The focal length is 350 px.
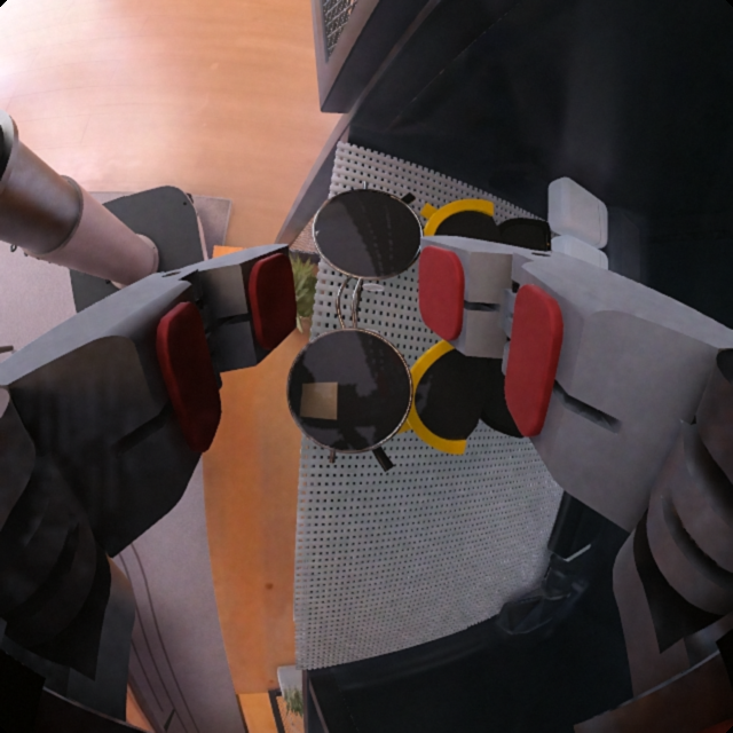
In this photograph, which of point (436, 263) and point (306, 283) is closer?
point (436, 263)

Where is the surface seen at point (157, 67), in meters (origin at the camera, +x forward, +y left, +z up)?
(1.010, 0.967, 1.386)

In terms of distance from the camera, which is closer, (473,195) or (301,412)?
(301,412)

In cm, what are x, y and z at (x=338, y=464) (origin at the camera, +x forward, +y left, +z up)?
(18.2, 1.5, -5.2)

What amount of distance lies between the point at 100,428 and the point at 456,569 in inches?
10.20

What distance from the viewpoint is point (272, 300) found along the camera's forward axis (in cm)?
11.5

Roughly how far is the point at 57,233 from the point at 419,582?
2.224 feet

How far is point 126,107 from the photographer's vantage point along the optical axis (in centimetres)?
100.7

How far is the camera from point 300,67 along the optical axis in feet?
4.09

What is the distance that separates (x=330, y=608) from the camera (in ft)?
0.64

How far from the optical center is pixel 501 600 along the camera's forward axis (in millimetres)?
265

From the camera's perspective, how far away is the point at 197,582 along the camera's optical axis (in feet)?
4.55

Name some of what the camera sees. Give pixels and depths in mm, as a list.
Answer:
- white perforated panel [515, 474]: 240 mm
- round dark sunglasses [332, 379]: 136 mm
- black cabinet [456, 151]: 189 mm

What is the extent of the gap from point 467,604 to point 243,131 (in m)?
1.68

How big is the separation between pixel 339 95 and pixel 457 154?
0.09 metres

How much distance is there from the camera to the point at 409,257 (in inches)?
5.80

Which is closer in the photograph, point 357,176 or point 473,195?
point 357,176

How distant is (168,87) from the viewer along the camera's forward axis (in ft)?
3.47
